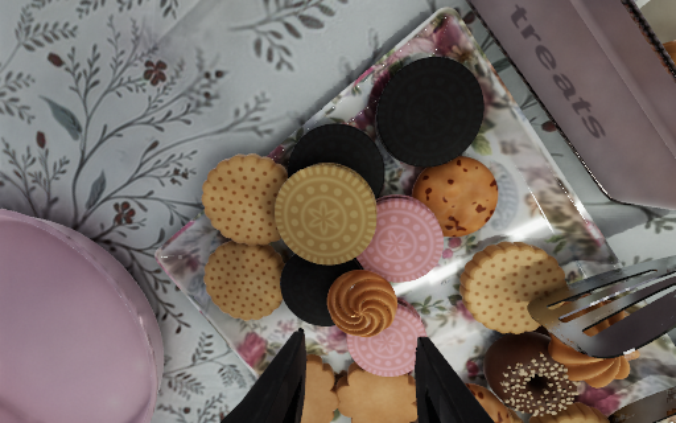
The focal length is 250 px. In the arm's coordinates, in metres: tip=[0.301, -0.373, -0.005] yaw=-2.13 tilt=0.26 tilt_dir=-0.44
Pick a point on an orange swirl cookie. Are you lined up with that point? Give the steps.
Orange swirl cookie: pixel (367, 308)
Going straight down, the gripper lands at: (361, 301)
Error right in the picture ≈ 0.003 m
Error up in the picture ≈ -0.005 m
Picture right, in the arm's axes = (cos(yaw), sin(yaw)) = (cos(-2.13), sin(-2.13)) = (-0.531, -0.848)
Picture up, in the arm's axes = (-sin(yaw), cos(yaw)) = (0.848, -0.531)
Move = error right · picture right + error up · picture up = 0.003 · (-0.531, -0.848) + (-0.005) · (0.848, -0.531) = (-0.006, 0.000) m
Target = tip + move = (0.301, -0.373) + (-0.006, 0.000) = (0.295, -0.373) m
Length of the move = √((-0.006)² + 0.000²) = 0.006 m
Lined up (within 0.02 m)? 0.006 < 0.02, so yes
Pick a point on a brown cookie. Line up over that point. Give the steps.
Brown cookie: pixel (460, 189)
Going straight down, the gripper lands at: (361, 301)
Error right in the picture ≈ 0.048 m
Error up in the picture ≈ 0.056 m
Picture right, in the arm's axes = (cos(yaw), sin(yaw)) = (cos(-2.13), sin(-2.13)) = (-0.531, -0.848)
Picture up, in the arm's axes = (-sin(yaw), cos(yaw)) = (0.848, -0.531)
Move = error right · picture right + error up · picture up = 0.048 · (-0.531, -0.848) + 0.056 · (0.848, -0.531) = (0.022, -0.070) m
Target = tip + move = (0.301, -0.373) + (0.022, -0.070) = (0.323, -0.443) m
Length of the move = √(0.022² + (-0.070)²) = 0.073 m
Lined up before the move (within 0.02 m)? 0.073 ≥ 0.02, so no
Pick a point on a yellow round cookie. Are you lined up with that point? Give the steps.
Yellow round cookie: pixel (491, 302)
Going straight down, the gripper lands at: (361, 301)
Error right in the picture ≈ 0.069 m
Error up in the picture ≈ -0.005 m
Picture right, in the arm's axes = (cos(yaw), sin(yaw)) = (cos(-2.13), sin(-2.13)) = (-0.531, -0.848)
Picture up, in the arm's axes = (-sin(yaw), cos(yaw)) = (0.848, -0.531)
Move = error right · picture right + error up · picture up = 0.069 · (-0.531, -0.848) + (-0.005) · (0.848, -0.531) = (-0.041, -0.056) m
Target = tip + move = (0.301, -0.373) + (-0.041, -0.056) = (0.260, -0.429) m
Length of the move = √((-0.041)² + (-0.056)²) = 0.069 m
Lined up (within 0.02 m)? 0.069 ≥ 0.02, so no
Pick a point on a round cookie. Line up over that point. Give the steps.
Round cookie: pixel (240, 180)
Going straight down, the gripper lands at: (361, 301)
Error right in the picture ≈ -0.062 m
Error up in the picture ≈ 0.060 m
Picture right, in the arm's axes = (cos(yaw), sin(yaw)) = (cos(-2.13), sin(-2.13)) = (-0.531, -0.848)
Picture up, in the arm's axes = (-sin(yaw), cos(yaw)) = (0.848, -0.531)
Move = error right · picture right + error up · picture up = -0.062 · (-0.531, -0.848) + 0.060 · (0.848, -0.531) = (0.084, 0.021) m
Target = tip + move = (0.301, -0.373) + (0.084, 0.021) = (0.385, -0.352) m
Length of the move = √(0.084² + 0.021²) = 0.087 m
Lined up before the move (within 0.02 m)? 0.087 ≥ 0.02, so no
